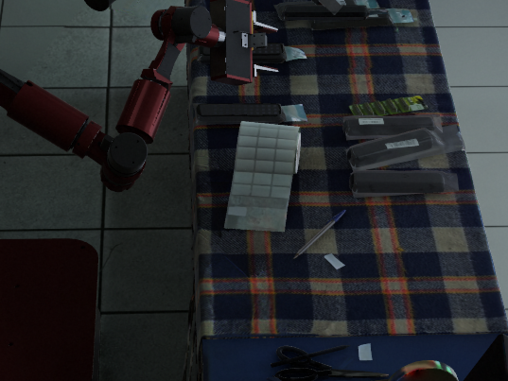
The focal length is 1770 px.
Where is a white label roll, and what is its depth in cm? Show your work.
Position in the image: (252, 192)
Edge pixels: (233, 173), (292, 182)
Size in pixels = √((292 − 233)² + (182 − 173)²) = 60 px
Real size ≈ 10.9 cm
Distance = focal length × real size ÷ size in pixels = 1770 × 10.9 ÷ 60 = 321.6 cm
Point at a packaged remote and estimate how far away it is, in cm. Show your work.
Position in the image: (310, 15)
Edge pixels: (281, 12), (387, 12)
Size in pixels = 387 − 281 = 106 px
Real size ≈ 21.8 cm
Distance = focal length × real size ÷ size in pixels = 1770 × 21.8 ÷ 106 = 364.0 cm
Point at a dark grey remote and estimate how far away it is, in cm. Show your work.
Position in the image: (412, 181)
Edge pixels: (349, 183), (457, 183)
Size in pixels = 457 − 349 = 108 px
Real size ≈ 20.0 cm
Distance = focal length × real size ÷ size in pixels = 1770 × 20.0 ÷ 108 = 327.8 cm
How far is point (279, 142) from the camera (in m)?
3.255
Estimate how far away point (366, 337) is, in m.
2.942
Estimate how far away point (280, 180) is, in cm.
322.8
